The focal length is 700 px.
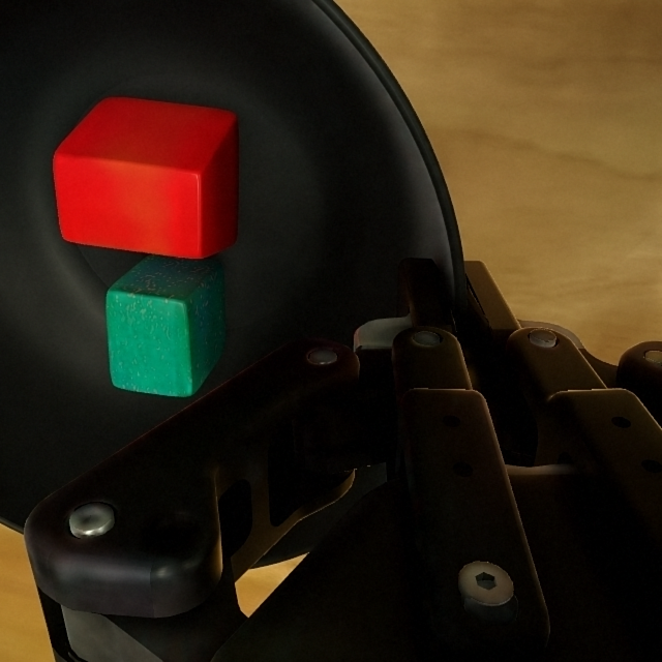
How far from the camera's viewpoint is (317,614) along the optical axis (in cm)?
7.4

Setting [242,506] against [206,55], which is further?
[206,55]

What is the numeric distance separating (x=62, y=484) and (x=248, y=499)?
0.441ft

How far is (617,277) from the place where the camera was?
0.778 feet

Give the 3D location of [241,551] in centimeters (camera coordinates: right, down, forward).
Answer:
(-1.3, 3.3, 10.6)

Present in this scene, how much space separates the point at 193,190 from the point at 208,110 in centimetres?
3.4

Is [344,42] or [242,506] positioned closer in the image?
[242,506]

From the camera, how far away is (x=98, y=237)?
0.18m

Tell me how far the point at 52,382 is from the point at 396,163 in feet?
0.44

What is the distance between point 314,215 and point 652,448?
0.441 feet

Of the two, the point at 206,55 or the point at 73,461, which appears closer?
the point at 206,55

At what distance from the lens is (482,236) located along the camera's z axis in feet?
0.79

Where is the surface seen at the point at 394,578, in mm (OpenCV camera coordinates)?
(7, 28, 79)

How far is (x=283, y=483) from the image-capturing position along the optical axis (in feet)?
0.40

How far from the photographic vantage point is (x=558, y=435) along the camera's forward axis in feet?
0.33

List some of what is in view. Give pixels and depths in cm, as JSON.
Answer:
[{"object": "green cube", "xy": [184, 345], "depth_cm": 19.8}, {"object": "red cube", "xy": [180, 204], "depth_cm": 17.7}]

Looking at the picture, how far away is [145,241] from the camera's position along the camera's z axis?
18.3cm

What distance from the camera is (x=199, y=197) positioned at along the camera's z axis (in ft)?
0.57
